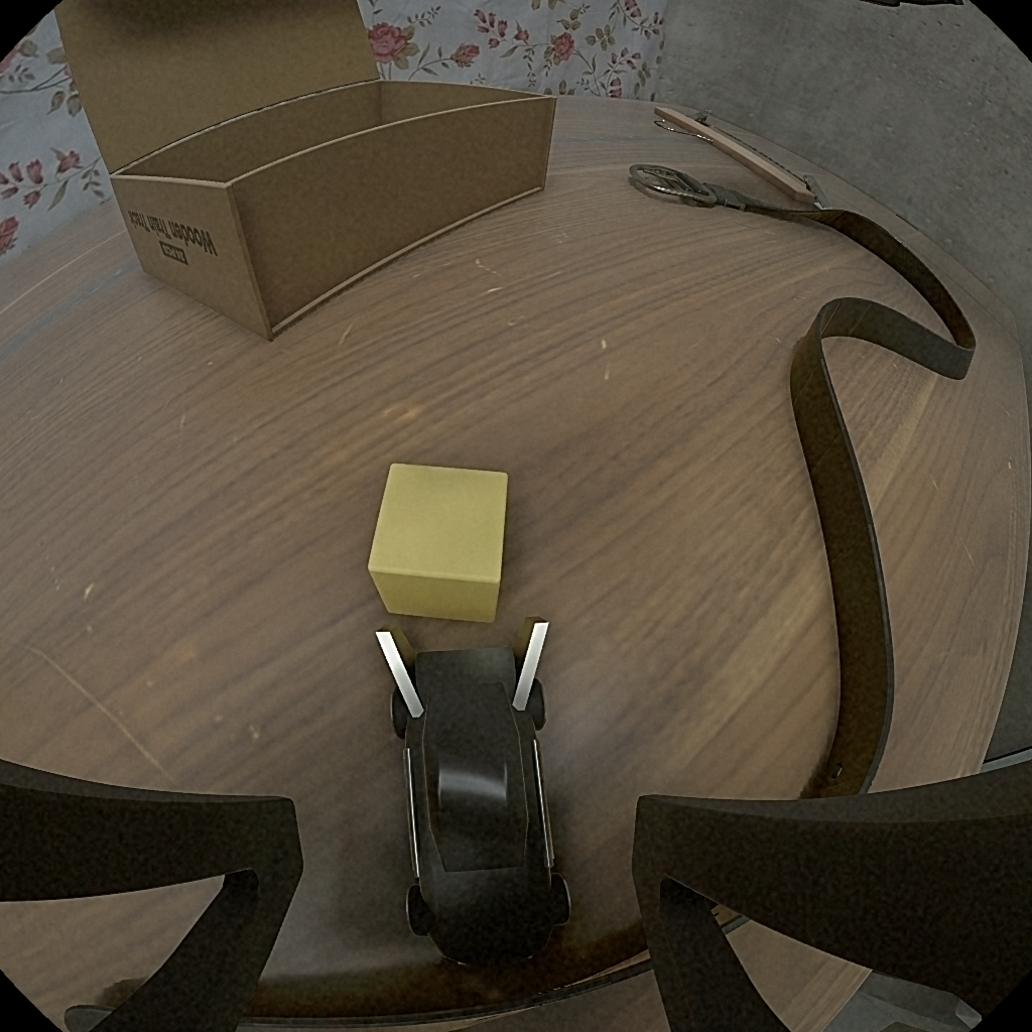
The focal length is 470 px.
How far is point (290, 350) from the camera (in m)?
0.155
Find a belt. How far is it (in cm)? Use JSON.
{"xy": [831, 484], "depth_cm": 12.9}
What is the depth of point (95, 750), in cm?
7.8
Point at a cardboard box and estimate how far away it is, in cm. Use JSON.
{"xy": [305, 228], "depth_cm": 14.1}
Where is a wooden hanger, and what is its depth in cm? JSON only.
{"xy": [751, 162], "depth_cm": 38.0}
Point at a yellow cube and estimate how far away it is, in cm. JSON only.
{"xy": [453, 567], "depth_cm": 8.8}
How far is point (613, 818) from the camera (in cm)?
8.8
